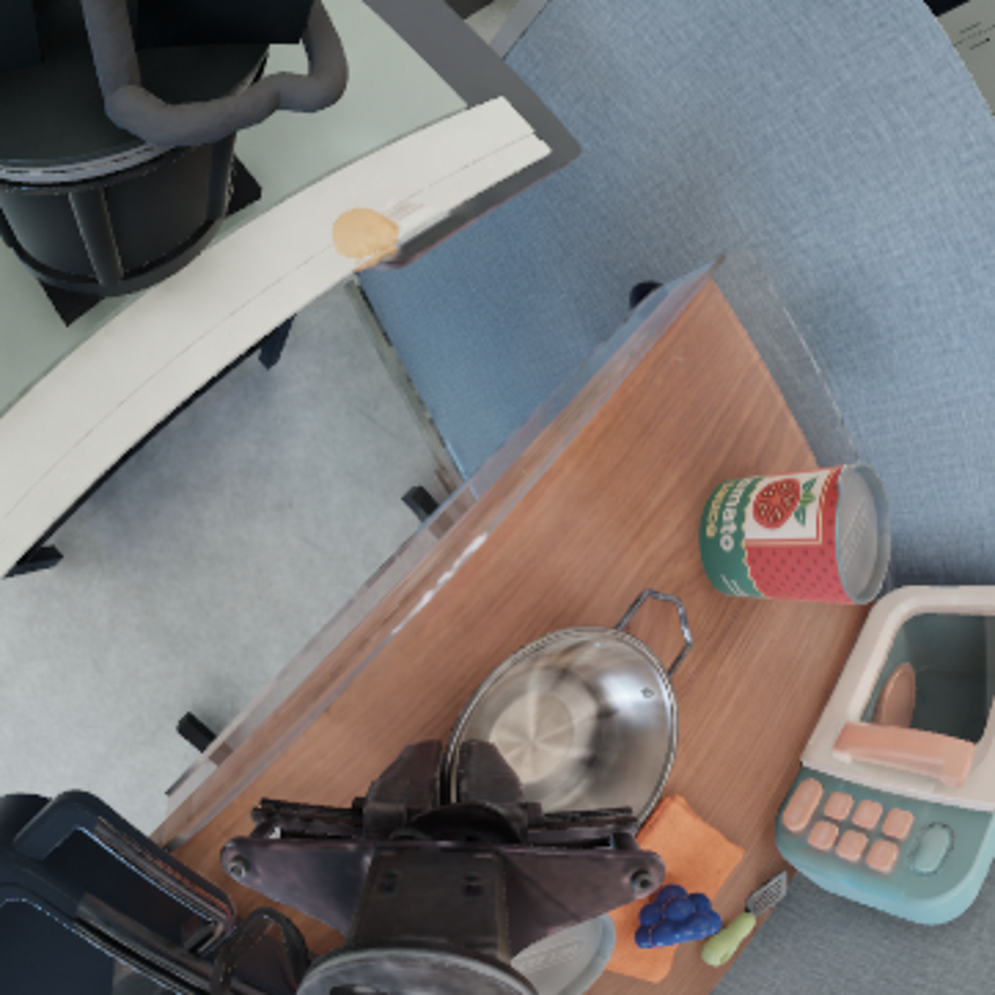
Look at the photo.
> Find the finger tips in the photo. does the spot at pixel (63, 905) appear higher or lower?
The spot at pixel (63, 905) is lower in the photo.
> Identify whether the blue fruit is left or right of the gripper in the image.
Right, that's it.
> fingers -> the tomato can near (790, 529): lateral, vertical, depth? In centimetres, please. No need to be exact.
Move the gripper 15cm to the right, 8cm up and 4cm forward.
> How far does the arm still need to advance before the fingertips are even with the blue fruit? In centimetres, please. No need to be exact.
Around 6cm to go.
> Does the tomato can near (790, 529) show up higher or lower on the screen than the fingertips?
In the image, the tomato can near (790, 529) appears higher than the fingertips.
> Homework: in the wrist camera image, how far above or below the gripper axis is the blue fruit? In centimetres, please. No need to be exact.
Moving 13cm down aligns it.
